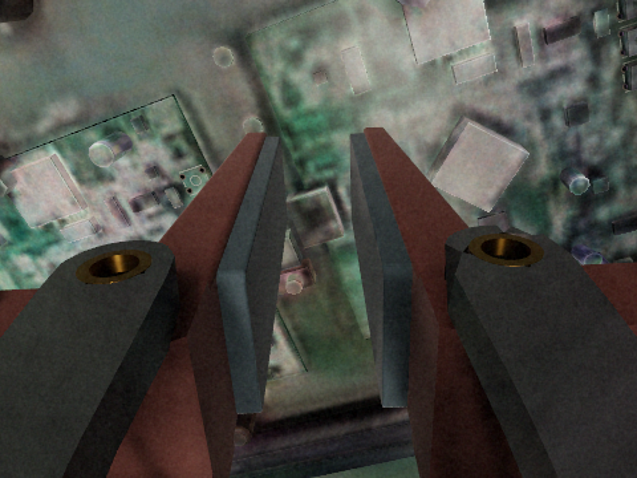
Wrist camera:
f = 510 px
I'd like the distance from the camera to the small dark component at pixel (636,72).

approximately 12.2 cm

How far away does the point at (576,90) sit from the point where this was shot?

approximately 12.8 cm

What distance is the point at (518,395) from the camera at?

approximately 2.7 cm

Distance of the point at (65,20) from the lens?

approximately 12.8 cm

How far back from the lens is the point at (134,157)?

approximately 14.3 cm

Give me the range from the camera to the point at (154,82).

approximately 13.4 cm

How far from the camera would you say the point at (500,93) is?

approximately 13.0 cm

